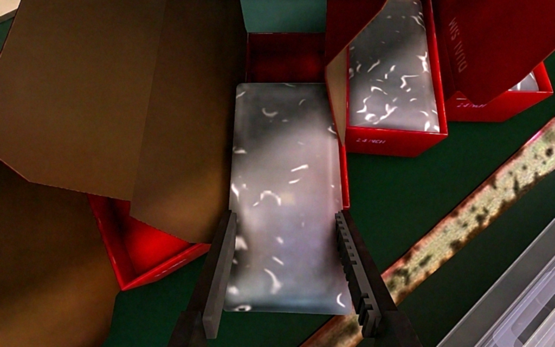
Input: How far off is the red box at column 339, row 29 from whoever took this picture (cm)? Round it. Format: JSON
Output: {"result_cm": 10}
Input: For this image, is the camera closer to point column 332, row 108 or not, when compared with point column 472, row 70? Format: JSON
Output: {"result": true}
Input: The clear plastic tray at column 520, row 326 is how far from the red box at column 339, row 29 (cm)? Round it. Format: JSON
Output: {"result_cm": 19}
